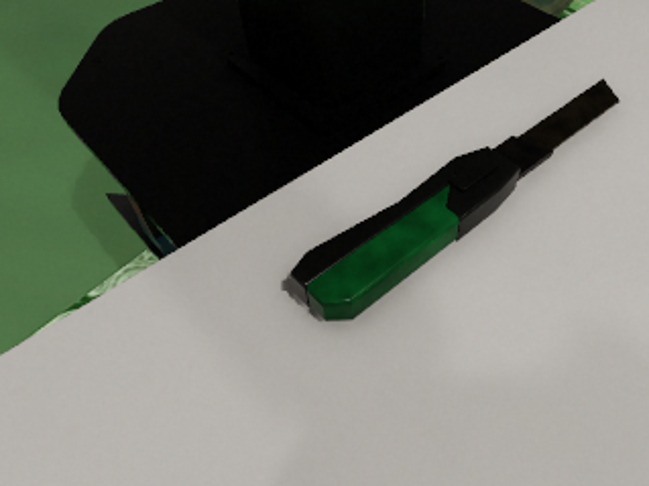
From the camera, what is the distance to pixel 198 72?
625mm

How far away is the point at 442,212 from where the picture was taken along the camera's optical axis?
304 mm

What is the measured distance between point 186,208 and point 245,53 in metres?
0.22

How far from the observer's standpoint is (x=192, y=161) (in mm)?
532

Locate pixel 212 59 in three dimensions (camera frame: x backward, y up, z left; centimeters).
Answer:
(-63.9, 20.3, 12.0)

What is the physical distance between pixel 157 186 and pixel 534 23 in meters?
0.47

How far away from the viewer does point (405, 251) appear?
0.947 ft

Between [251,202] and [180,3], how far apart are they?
37.1 cm

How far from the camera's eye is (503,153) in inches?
13.44

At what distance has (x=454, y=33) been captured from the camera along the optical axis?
64.2 centimetres

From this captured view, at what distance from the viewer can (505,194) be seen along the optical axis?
0.33 metres

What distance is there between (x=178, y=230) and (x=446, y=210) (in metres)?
0.26

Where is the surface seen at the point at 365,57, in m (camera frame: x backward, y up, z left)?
(-0.533, 0.176, -0.043)

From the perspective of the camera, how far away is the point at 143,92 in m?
0.61
